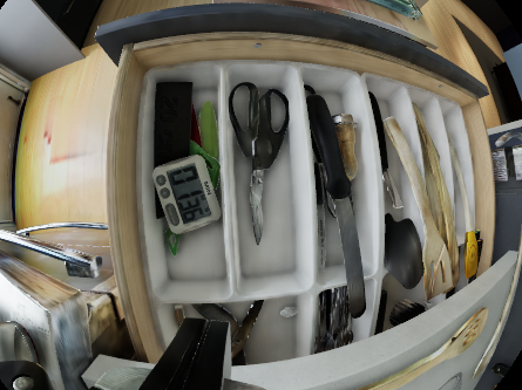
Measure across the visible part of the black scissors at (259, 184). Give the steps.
Physical span ≈ 18.9 cm
Edge pixels: (259, 92), (259, 244)
Apparent span = 244 - 92 = 152 px
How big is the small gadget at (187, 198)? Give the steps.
Physical span ≈ 8.1 cm
Edge pixels: (175, 160), (198, 228)
Apparent span = √((198 - 175)² + (228 - 160)²) = 72 px
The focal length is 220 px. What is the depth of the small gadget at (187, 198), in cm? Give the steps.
Depth = focal length × physical span / apparent span = 220 × 8.1 / 72 = 24.8 cm
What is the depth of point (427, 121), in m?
0.291
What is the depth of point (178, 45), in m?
0.184
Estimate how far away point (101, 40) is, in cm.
15.2
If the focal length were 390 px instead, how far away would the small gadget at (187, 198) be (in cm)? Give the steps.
Depth = focal length × physical span / apparent span = 390 × 8.1 / 72 = 43.9 cm
